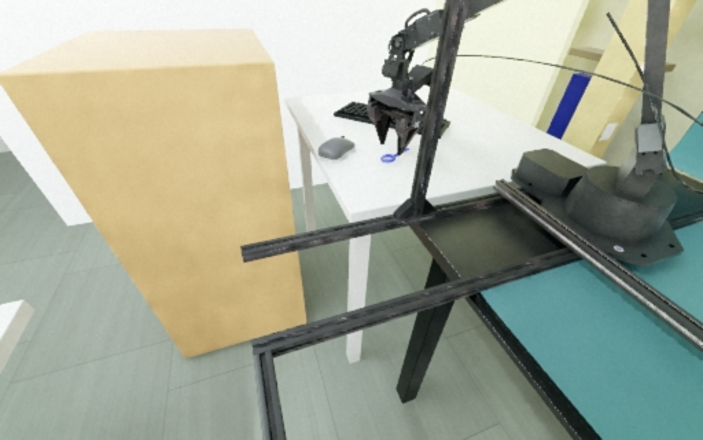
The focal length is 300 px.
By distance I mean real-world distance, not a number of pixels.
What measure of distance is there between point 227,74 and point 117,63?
7.63 inches

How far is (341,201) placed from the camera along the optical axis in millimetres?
636

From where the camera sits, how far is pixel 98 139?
58.5cm

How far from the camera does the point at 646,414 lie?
32.1 cm

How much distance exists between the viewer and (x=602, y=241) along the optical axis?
1.620ft

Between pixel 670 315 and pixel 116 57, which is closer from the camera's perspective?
pixel 670 315

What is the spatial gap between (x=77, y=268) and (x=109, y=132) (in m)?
1.22

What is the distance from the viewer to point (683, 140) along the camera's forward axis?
2.342 ft

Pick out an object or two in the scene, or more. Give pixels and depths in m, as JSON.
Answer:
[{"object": "keyboard", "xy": [348, 110], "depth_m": 0.982}, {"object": "mouse", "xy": [339, 146], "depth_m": 0.748}, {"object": "box", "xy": [210, 112], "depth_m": 0.623}]

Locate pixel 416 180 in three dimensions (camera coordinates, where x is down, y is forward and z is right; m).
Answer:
(-0.067, 0.510, 0.112)

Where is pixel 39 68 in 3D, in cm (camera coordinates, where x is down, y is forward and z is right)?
(-26.5, 52.1, -54.5)

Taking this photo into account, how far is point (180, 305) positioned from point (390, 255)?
0.95 metres

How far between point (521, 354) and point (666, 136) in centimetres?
100.5

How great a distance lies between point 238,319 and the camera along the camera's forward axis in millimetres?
1051

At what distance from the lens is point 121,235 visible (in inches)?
28.34

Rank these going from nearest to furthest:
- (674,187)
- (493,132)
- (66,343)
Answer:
(674,187)
(493,132)
(66,343)

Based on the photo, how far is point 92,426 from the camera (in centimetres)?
91.8

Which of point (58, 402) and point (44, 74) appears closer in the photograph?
point (44, 74)
